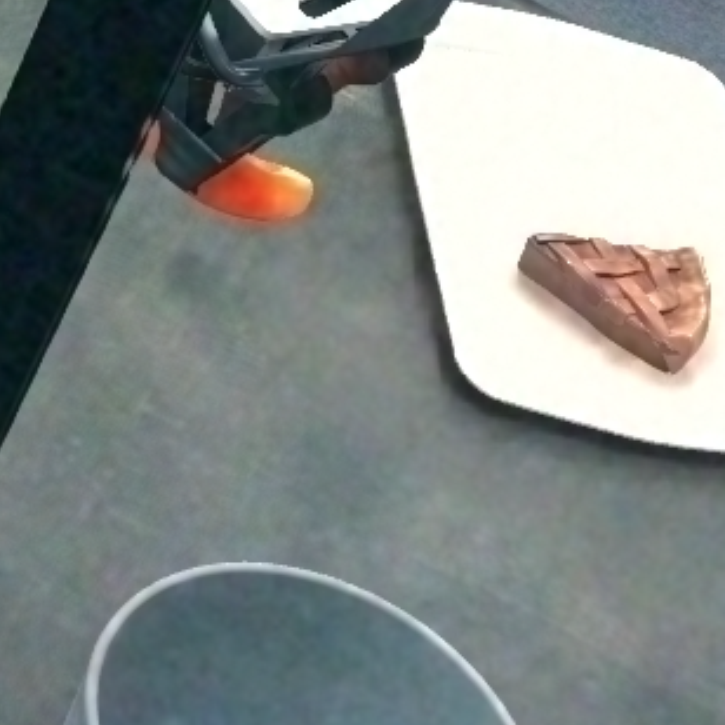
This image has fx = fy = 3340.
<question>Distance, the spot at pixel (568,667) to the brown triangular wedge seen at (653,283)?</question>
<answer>185 mm</answer>
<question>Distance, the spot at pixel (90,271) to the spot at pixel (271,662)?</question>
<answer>243 mm</answer>
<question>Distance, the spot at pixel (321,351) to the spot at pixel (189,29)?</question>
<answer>662 mm</answer>
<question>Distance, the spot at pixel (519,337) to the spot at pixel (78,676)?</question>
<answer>254 mm</answer>
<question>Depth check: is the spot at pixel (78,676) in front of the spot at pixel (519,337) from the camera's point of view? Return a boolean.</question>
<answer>true</answer>
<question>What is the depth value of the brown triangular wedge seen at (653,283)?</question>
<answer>1191 mm</answer>
